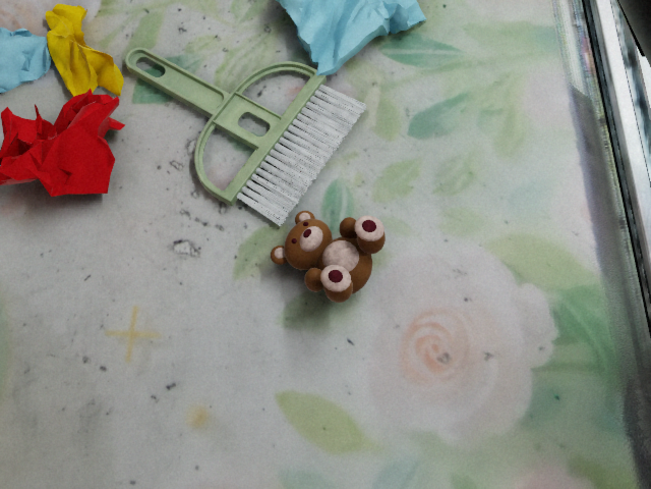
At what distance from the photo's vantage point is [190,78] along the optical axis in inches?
22.22

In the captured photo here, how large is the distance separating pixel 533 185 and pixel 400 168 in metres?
0.08

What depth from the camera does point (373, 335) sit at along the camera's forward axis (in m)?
0.49

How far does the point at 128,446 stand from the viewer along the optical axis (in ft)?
1.57

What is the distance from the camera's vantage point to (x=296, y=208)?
0.53 metres

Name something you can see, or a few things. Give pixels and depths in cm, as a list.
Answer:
- yellow paper scrap (67,23): 59.0 cm
- light green hand brush (179,88): 56.2 cm
- brown toy bear (339,256): 47.9 cm
- red paper scrap (39,142): 50.9 cm

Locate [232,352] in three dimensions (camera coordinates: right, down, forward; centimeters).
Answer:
(-5.3, 6.2, 49.6)

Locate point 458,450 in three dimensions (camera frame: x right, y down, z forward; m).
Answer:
(0.071, 0.111, 0.467)

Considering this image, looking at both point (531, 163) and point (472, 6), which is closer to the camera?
point (531, 163)

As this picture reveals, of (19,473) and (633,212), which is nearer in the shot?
(19,473)

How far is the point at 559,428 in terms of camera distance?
0.47 metres

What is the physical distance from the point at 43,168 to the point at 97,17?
0.14 meters

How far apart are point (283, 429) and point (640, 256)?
0.786 ft

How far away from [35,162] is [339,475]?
249 mm

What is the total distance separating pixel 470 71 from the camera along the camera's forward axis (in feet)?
1.84

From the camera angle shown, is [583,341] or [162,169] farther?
[162,169]

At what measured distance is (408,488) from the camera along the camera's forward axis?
0.46 meters

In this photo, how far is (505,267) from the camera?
0.51m
